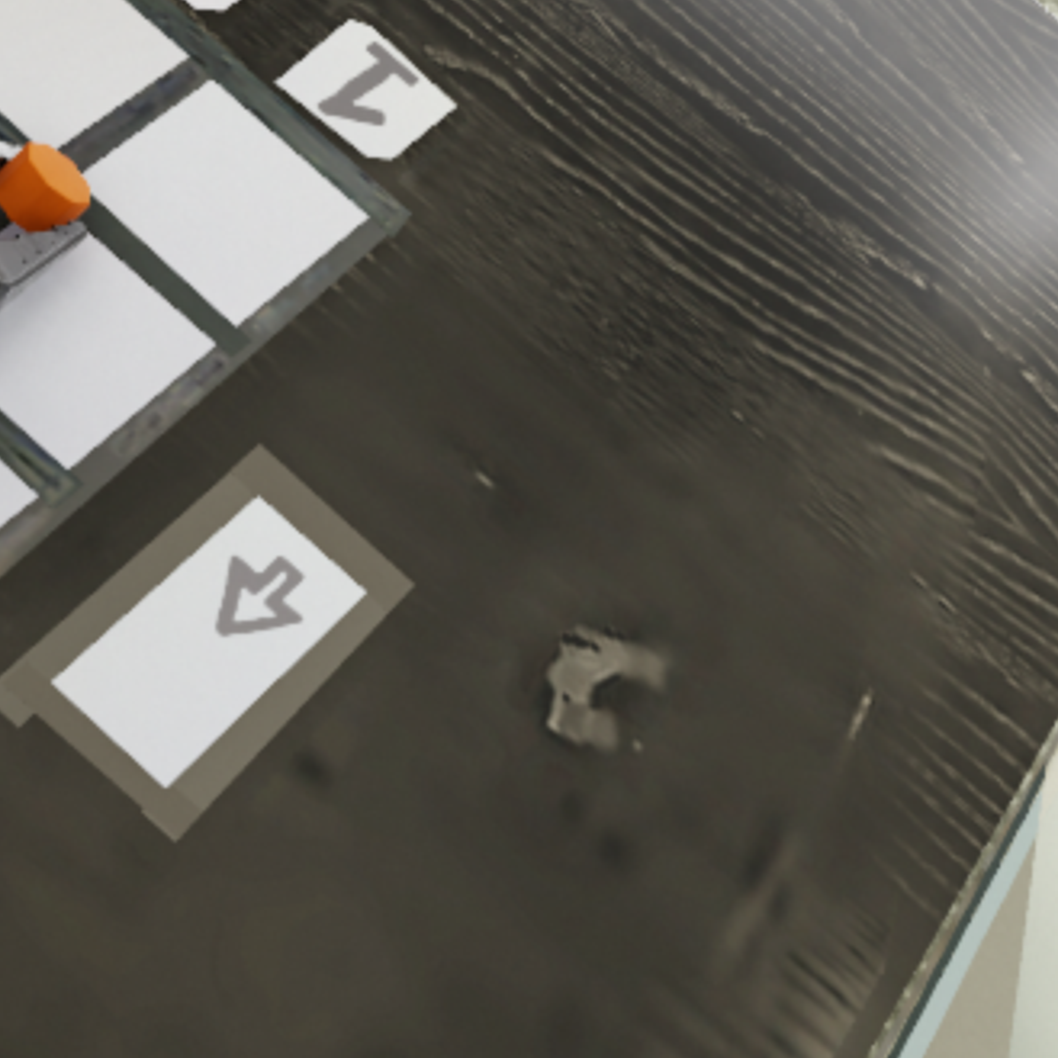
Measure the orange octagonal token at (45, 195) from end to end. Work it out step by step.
Physical span ≈ 3.1 cm
Opposite edges: (11, 161), (72, 221)
Span in the image = √((72 - 11)² + (221 - 161)²) = 86 px
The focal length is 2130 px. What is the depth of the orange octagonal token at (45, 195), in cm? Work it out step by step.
Distance from the camera = focal length × physical span / span in the image = 2130 × 3.1 / 86 = 76.8 cm
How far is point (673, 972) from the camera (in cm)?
75.6
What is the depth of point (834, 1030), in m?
0.770
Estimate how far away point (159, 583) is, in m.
0.753
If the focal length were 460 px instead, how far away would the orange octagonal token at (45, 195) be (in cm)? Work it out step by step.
Distance from the camera = focal length × physical span / span in the image = 460 × 3.1 / 86 = 16.6 cm
